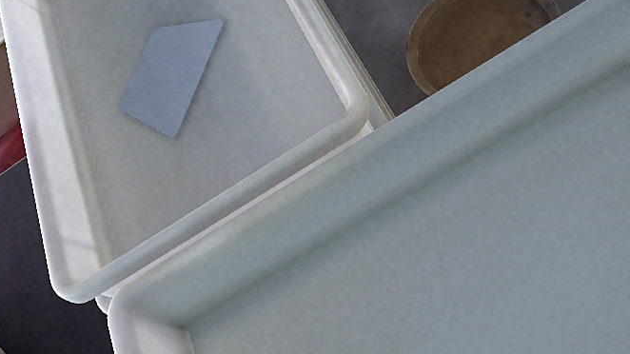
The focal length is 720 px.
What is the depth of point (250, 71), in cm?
68.4
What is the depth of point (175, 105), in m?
0.71
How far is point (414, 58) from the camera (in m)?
0.75
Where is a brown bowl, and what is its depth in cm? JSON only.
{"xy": [418, 79], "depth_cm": 73.3}
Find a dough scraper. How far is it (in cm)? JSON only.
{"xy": [149, 98], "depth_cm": 72.6}
